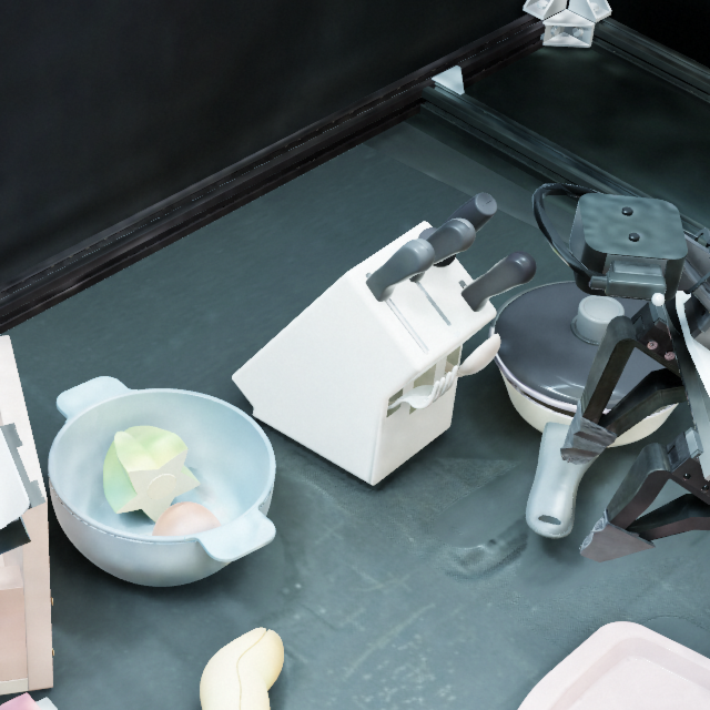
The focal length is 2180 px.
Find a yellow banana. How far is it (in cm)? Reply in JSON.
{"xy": [245, 659], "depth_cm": 107.2}
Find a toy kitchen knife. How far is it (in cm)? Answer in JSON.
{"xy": [463, 232], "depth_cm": 113.4}
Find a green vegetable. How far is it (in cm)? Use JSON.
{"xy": [160, 477], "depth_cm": 116.3}
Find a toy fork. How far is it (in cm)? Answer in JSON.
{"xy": [425, 395], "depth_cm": 117.6}
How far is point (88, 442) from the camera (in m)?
1.187
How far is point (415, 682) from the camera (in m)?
1.113
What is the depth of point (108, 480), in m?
1.175
